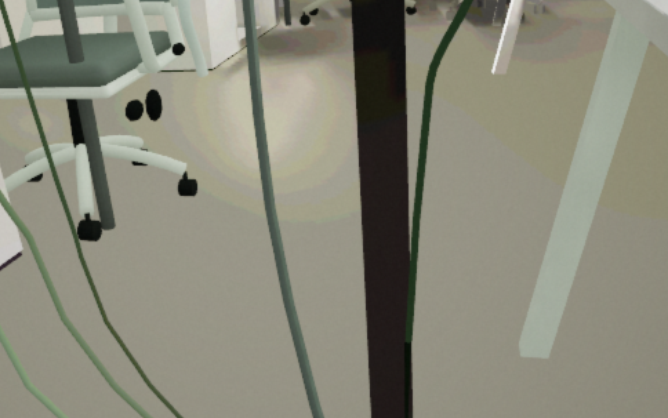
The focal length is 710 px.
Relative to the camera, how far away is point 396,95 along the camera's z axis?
1.624 ft

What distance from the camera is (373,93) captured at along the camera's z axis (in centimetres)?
49.2

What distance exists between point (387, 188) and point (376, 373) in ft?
0.554

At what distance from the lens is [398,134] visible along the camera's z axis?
1.664 ft

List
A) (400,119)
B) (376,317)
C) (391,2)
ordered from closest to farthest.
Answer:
(391,2) → (400,119) → (376,317)

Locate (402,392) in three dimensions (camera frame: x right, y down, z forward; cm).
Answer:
(5.5, 15.1, 60.3)

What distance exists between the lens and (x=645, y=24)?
55.8 centimetres

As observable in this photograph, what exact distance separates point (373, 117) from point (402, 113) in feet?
0.070

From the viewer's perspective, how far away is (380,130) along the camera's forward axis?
503 millimetres

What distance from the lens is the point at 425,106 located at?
1.623 ft

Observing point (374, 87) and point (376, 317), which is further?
point (376, 317)

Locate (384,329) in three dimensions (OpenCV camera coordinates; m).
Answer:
(0.039, 0.095, 0.574)

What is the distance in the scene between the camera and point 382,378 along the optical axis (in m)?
0.596

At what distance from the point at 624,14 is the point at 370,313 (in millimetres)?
335

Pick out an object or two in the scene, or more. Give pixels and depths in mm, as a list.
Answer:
- black stand [388, 304]: 564 mm

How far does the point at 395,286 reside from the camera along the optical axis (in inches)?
21.95
